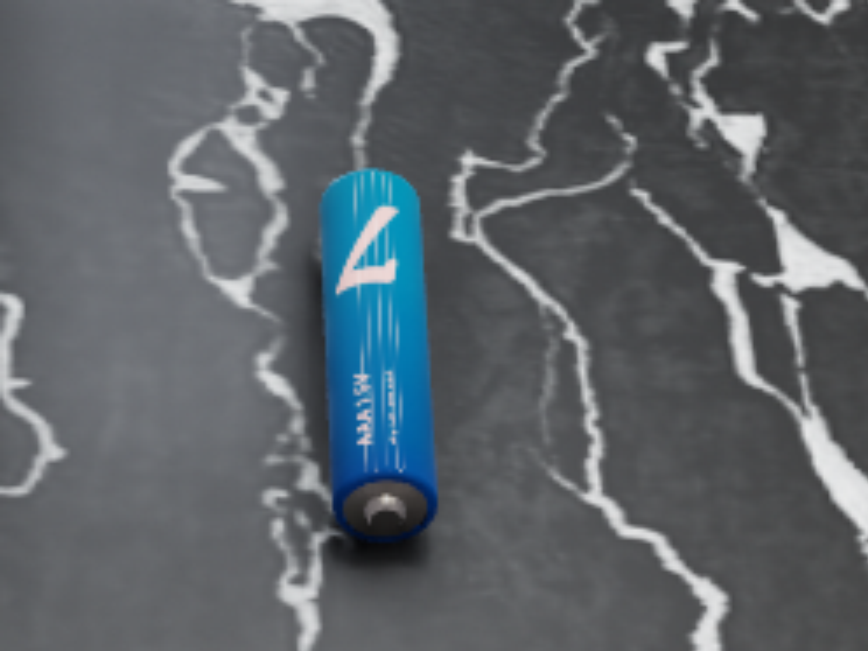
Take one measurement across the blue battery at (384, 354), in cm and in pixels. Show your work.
Actual size ≈ 1.0 cm
Opposite edges: (325, 357), (429, 353)
Size in the image = √((429 − 325)² + (357 − 353)²) = 104 px
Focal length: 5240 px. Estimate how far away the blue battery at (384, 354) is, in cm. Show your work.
Distance from the camera = focal length × actual size / size in the image = 5240 × 1.0 / 104 = 50.4 cm
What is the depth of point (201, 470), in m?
0.519
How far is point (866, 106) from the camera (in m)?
0.569
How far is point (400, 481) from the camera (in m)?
0.509
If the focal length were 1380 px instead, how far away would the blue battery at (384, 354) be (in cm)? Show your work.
Distance from the camera = focal length × actual size / size in the image = 1380 × 1.0 / 104 = 13.3 cm
